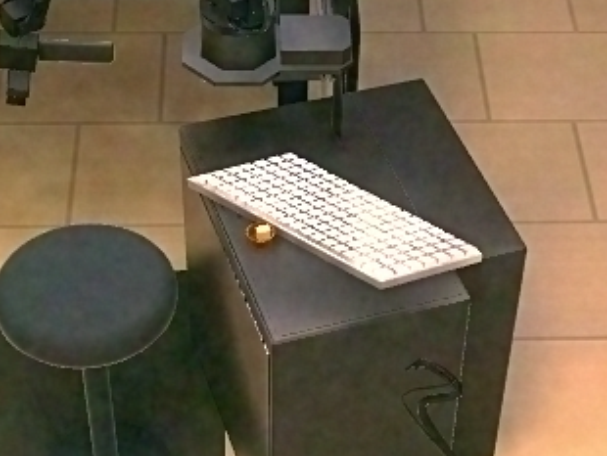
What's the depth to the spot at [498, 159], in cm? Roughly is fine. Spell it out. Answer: three hundred twenty-four centimetres
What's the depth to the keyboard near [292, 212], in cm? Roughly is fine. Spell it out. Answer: two hundred thirty-two centimetres
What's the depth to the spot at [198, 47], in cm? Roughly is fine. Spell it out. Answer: two hundred nineteen centimetres
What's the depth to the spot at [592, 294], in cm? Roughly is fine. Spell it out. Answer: two hundred ninety-five centimetres
